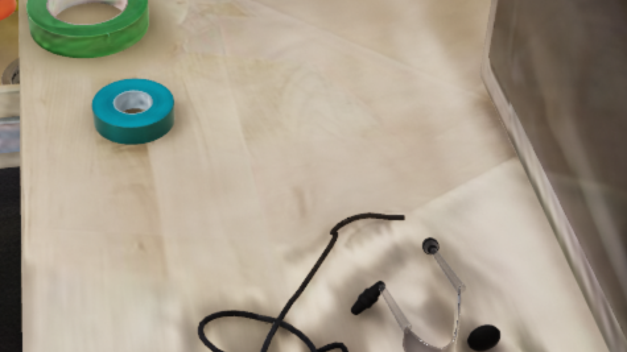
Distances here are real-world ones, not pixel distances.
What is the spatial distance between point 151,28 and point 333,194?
0.984 feet

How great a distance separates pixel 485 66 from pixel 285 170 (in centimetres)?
21.1

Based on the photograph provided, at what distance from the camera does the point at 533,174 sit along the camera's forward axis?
92.9 centimetres

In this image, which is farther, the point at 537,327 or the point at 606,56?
the point at 537,327

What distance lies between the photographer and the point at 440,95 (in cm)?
106.6

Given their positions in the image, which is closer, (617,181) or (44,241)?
(617,181)

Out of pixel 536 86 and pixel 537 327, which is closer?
pixel 537 327

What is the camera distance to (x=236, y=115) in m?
1.034

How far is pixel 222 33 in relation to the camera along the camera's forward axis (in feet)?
3.713

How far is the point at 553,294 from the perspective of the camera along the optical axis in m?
0.876

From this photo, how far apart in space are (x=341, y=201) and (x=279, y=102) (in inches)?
5.70

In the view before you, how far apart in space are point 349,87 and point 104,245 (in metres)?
0.296

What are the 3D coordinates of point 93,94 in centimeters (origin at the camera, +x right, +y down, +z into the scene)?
(-20.3, -7.5, 105.1)

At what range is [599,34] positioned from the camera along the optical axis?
0.776 m

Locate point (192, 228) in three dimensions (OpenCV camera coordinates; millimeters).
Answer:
(-98, 43, 919)

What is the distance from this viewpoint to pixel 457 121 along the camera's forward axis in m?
1.036

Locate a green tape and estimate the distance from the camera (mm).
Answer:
[64, 33], 1079 mm

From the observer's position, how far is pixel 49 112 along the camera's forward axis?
40.47 inches
